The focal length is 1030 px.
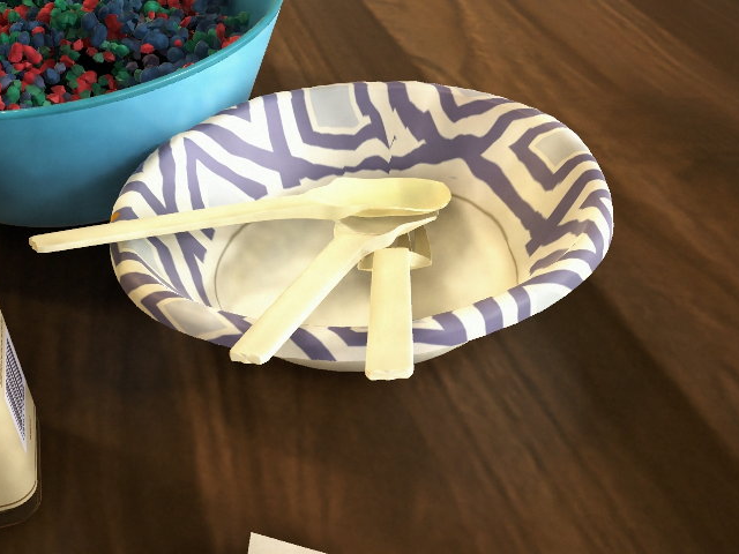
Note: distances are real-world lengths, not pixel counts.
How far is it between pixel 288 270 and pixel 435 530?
0.119 meters

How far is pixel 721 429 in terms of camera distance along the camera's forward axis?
286 mm

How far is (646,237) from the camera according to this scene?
357 mm

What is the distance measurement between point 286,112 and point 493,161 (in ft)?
0.253

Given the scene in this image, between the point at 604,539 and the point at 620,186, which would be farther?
the point at 620,186

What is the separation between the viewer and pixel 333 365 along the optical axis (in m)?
0.300

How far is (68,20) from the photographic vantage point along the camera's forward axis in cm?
40.6

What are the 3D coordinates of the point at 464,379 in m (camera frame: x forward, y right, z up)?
(0.307, 0.028, -0.030)

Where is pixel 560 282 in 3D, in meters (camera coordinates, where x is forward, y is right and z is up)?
(0.276, 0.051, -0.001)

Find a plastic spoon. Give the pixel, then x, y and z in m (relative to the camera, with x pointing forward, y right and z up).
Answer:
(303, 293), at (0.275, -0.018, -0.004)

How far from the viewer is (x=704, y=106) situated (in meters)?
0.425

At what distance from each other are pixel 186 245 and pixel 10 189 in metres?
0.068

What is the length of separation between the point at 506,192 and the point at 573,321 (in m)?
0.054

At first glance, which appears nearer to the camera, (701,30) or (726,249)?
(726,249)

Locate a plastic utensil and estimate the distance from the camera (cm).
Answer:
(389,339), 24.5 cm

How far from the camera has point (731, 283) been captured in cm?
33.5

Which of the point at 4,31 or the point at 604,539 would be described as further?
the point at 4,31

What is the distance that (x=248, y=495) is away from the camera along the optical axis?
27.6 cm

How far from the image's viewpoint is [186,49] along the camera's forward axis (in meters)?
0.406
